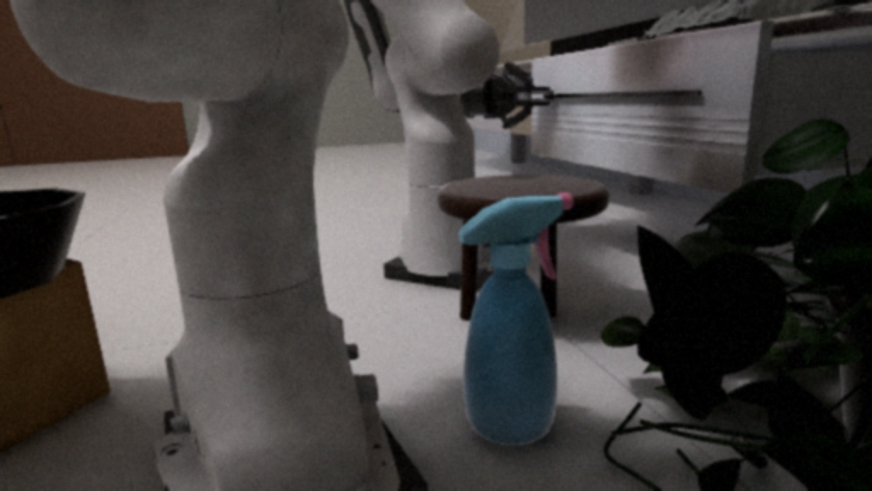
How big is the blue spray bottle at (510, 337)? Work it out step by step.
True size ≈ 15.2 cm
Endpoints: (510, 269), (510, 444)
Size in the image = 444 − 269 = 175 px
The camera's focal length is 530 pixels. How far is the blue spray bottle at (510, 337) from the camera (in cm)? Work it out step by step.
Depth = focal length × true size / size in the image = 530 × 15.2 / 175 = 46.0 cm
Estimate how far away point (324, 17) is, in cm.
41.2
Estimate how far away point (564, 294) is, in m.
0.81
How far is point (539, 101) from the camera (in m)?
1.00
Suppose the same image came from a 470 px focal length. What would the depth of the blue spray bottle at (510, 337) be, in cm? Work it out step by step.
Depth = focal length × true size / size in the image = 470 × 15.2 / 175 = 40.8 cm
